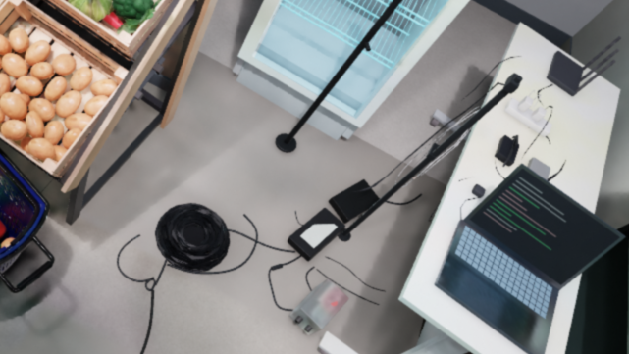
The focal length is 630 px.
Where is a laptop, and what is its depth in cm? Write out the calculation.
Pixel: (520, 249)
Edges: (480, 319), (568, 196)
Apparent size = sqrt((568 - 480)**2 + (319 - 196)**2) = 151 px
Real size ~ 41.8 cm
Distance = focal length * real size / apparent size = 630 * 41.8 / 151 = 174.4 cm
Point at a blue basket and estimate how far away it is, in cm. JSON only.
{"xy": [12, 173], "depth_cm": 190.9}
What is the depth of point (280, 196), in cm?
257.8
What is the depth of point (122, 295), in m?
2.158
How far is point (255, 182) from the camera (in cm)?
257.8
